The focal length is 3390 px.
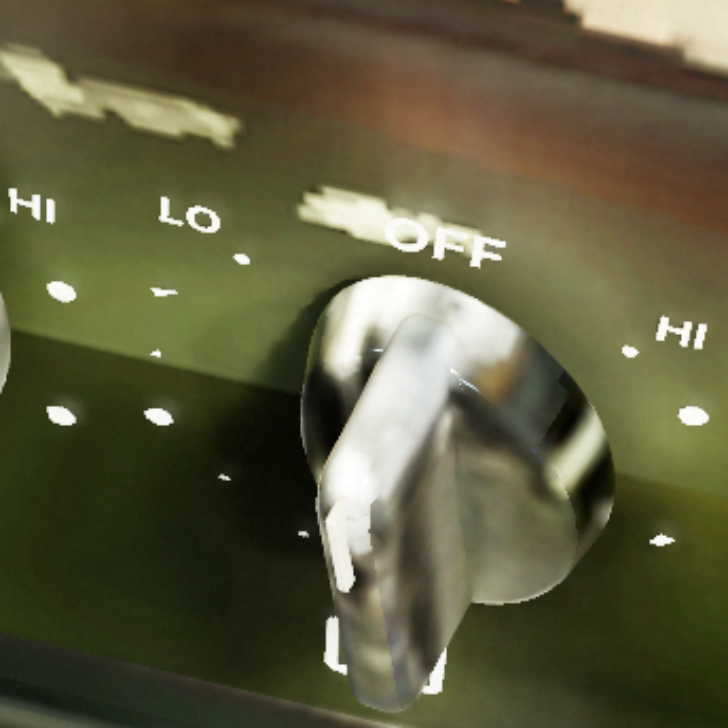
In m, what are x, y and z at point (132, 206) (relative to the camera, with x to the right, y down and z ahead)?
(-0.026, -0.018, 0.385)

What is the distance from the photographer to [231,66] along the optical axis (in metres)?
0.362

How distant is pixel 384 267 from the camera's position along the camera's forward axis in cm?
38.2

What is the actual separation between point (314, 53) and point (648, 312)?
4.9cm

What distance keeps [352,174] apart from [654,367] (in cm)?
4.2

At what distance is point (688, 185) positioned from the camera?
0.358m

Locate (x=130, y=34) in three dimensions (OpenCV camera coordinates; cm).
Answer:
(-2.5, -3.5, 36.3)

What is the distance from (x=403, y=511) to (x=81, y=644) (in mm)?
100

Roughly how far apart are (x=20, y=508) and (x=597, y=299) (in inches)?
3.79

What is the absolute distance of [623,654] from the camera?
42.8 centimetres

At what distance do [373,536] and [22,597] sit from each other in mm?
100

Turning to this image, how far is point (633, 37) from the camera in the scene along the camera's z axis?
0.346 m

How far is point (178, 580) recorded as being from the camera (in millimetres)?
441

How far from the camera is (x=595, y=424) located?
384mm

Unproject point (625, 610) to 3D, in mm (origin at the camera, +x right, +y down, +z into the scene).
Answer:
(32, 31, 421)

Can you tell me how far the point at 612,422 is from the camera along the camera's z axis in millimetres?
392

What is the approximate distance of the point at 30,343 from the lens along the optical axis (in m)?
0.409
